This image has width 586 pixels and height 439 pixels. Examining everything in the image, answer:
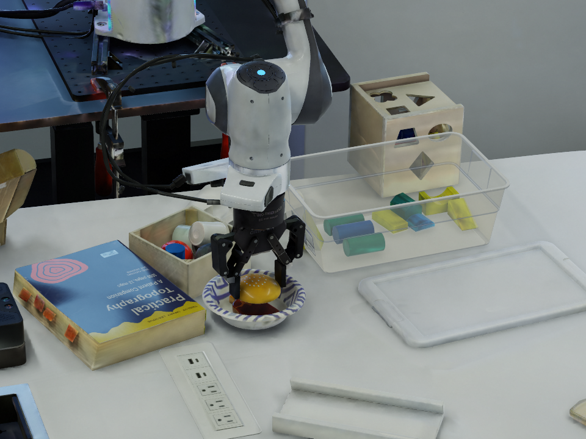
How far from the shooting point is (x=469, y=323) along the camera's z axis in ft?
10.770

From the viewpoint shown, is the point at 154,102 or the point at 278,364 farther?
the point at 154,102

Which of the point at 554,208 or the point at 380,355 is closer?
the point at 380,355

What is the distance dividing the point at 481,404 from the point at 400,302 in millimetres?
281

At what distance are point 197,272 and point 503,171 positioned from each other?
25.69 inches

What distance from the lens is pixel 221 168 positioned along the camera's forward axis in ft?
10.563

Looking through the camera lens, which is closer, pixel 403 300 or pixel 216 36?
pixel 403 300

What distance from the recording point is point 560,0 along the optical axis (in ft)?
16.028

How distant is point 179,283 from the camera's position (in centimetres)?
332.9

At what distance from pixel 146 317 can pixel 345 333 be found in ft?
0.958

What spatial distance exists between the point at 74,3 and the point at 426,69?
134.8 cm

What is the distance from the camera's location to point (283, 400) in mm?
3105

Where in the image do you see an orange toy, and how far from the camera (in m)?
(260, 293), 3.246 m

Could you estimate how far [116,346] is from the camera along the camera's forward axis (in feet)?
10.371

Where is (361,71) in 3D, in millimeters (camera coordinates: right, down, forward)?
(148, -321, 4823)

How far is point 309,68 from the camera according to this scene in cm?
319.4

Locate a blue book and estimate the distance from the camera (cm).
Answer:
(116,308), 322.3 cm

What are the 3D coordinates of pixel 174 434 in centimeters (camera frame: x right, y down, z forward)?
(-16.0, 29.1, 302.6)

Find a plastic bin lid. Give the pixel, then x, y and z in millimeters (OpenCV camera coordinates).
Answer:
(455, 295), at (243, 114, 3352)

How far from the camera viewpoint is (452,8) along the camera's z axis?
481.5cm
